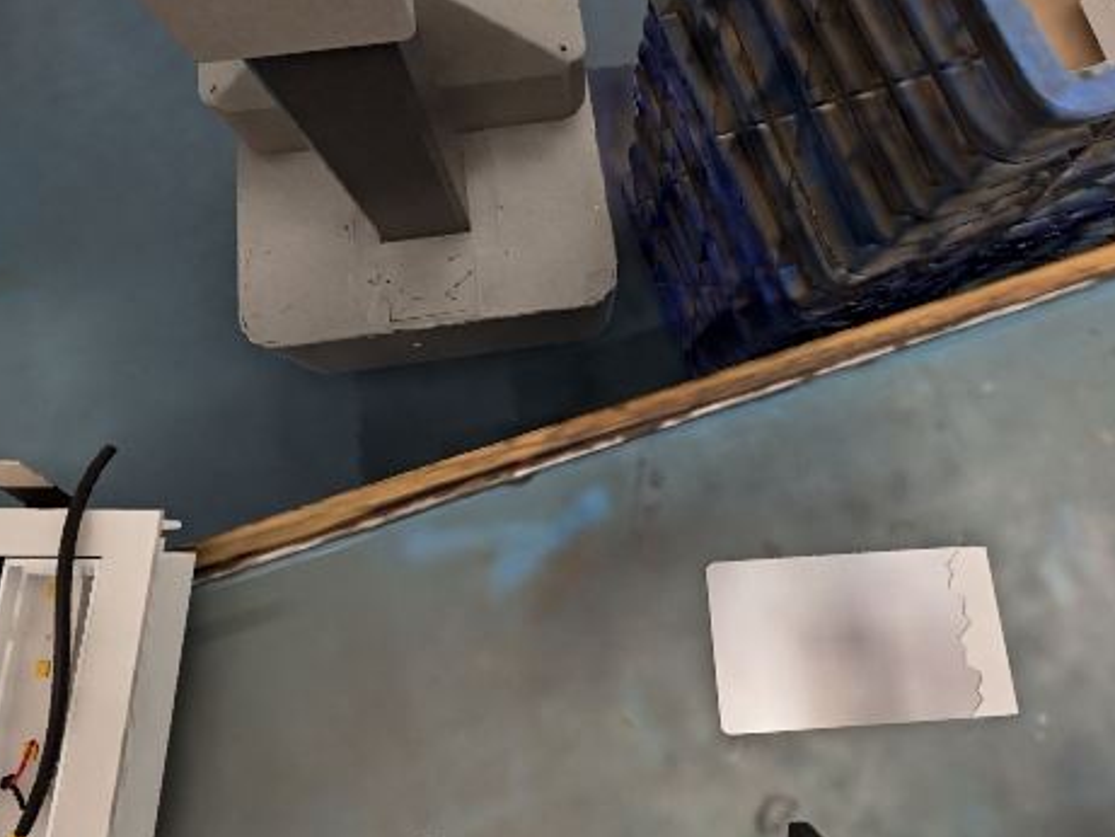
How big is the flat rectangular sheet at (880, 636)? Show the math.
Physical size ≈ 9.3 cm
Endpoints: (713, 648), (1000, 629)
Size in the image = √((1000 - 713)² + (648 - 629)²) = 288 px
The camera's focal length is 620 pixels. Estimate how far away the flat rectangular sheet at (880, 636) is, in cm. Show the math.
Depth = focal length × physical size / size in the image = 620 × 9.3 / 288 = 20.0 cm
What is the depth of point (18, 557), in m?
0.170
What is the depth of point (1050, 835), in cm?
18.8
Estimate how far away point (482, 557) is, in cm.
20.5
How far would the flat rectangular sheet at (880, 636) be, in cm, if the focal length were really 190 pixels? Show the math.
Depth = focal length × physical size / size in the image = 190 × 9.3 / 288 = 6.1 cm
